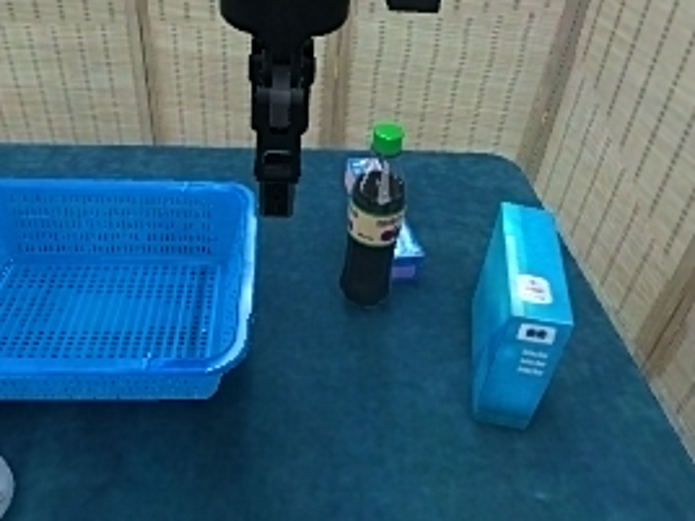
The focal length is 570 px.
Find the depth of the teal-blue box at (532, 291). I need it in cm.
Approximately 54.3 cm.

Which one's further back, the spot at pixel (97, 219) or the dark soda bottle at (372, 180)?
The spot at pixel (97, 219).

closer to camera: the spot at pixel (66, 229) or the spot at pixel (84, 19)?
The spot at pixel (66, 229).

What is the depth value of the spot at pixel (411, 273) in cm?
Approximately 75.2 cm.

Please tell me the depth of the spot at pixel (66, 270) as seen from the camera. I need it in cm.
Approximately 70.1 cm.

